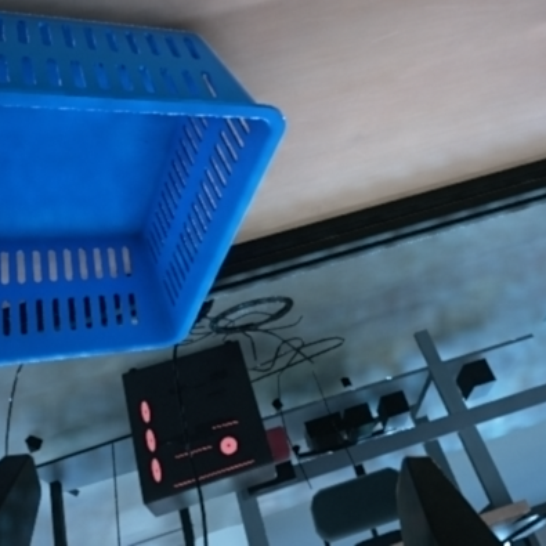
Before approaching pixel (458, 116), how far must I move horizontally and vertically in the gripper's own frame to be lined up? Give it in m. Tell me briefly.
You'd move 0.108 m right and 0.052 m down.
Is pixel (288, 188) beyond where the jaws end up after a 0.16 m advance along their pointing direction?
yes
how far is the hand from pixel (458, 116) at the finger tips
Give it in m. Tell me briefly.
Approximately 0.268 m.
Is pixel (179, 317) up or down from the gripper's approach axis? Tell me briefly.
You'd move down.
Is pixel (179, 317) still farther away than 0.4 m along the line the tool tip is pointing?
no
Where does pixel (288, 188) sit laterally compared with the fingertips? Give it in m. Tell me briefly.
Roughly 0.021 m right.
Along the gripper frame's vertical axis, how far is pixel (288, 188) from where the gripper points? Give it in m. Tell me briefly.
Go 0.087 m down.
